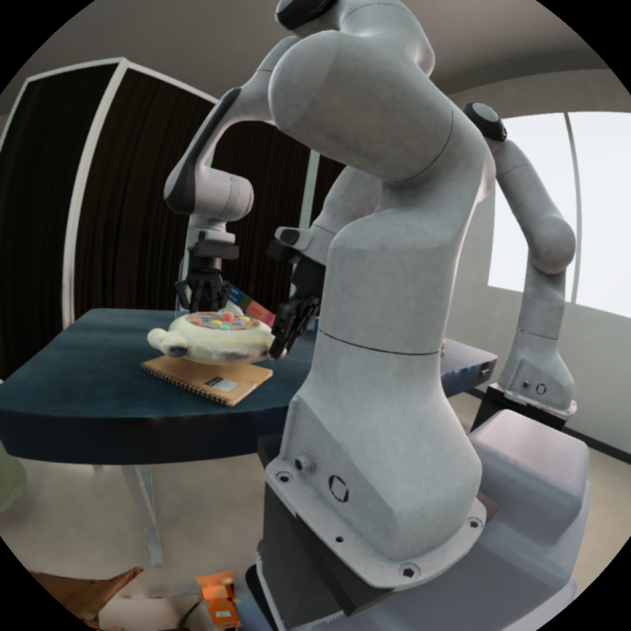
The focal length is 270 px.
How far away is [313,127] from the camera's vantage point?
0.478ft

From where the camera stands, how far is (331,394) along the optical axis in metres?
0.189

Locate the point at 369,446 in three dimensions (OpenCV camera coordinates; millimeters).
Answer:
(35, 84, 155)

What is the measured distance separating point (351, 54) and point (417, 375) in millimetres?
222

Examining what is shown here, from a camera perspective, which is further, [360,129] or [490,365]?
[490,365]

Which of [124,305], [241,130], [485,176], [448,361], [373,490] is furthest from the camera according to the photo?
[241,130]

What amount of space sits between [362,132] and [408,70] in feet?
0.213

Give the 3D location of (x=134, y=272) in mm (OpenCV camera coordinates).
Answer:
(-727, -172, 886)

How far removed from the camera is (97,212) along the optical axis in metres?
0.688

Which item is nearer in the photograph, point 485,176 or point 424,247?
point 424,247

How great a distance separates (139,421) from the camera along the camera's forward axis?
27.3 centimetres

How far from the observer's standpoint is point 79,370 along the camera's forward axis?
32.7cm

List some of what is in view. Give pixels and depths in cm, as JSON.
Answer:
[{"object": "white toy", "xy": [217, 342], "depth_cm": 37.4}]

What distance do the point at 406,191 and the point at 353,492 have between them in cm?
24.6

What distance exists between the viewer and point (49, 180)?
0.517m

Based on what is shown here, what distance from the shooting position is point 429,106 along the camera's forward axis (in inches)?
5.40

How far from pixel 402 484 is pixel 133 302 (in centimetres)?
112.1

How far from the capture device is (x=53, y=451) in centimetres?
20.5
